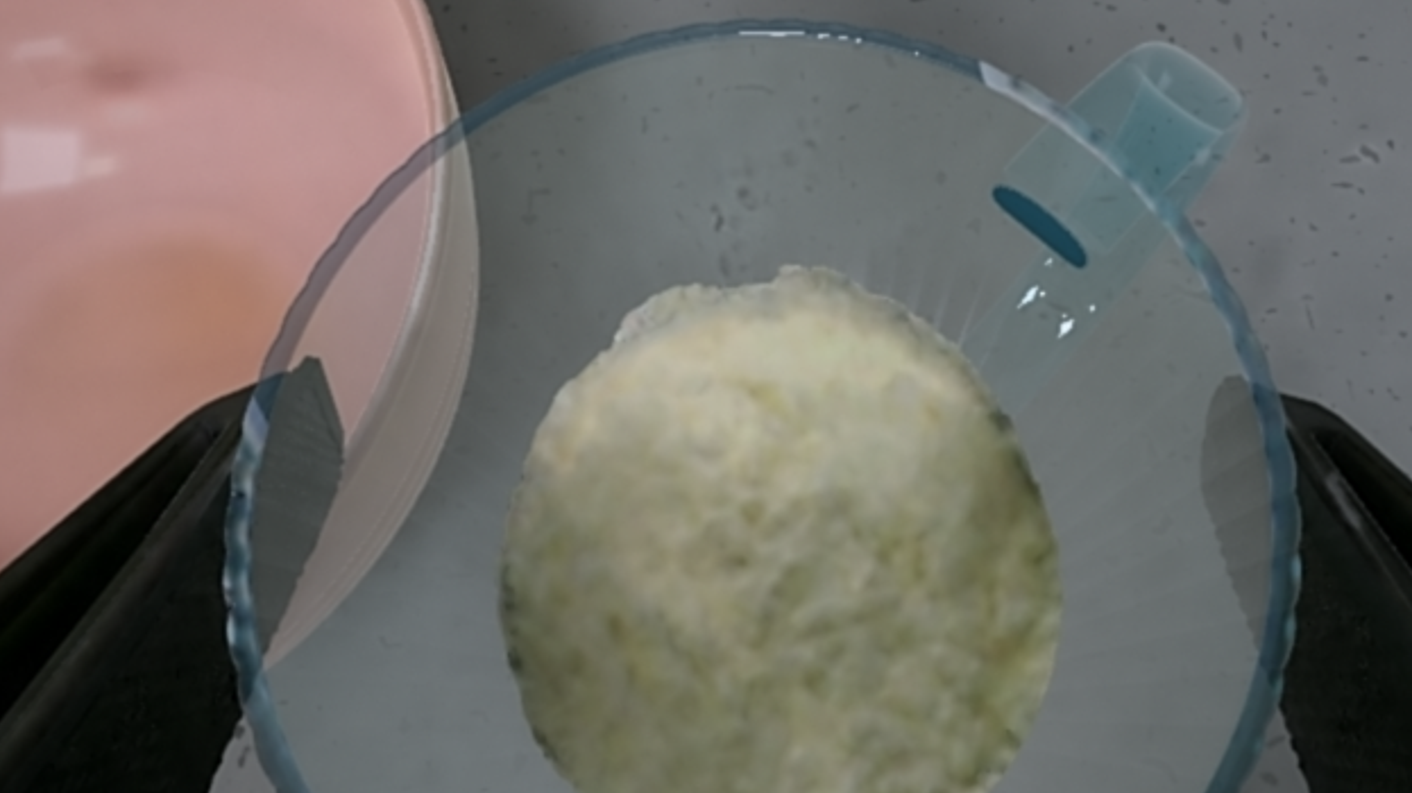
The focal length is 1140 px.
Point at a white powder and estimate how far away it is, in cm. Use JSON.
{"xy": [715, 483], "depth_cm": 14.2}
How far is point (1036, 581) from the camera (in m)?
0.14
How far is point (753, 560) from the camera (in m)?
0.14
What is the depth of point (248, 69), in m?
0.20
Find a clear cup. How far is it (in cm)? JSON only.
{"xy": [676, 150], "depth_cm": 11.7}
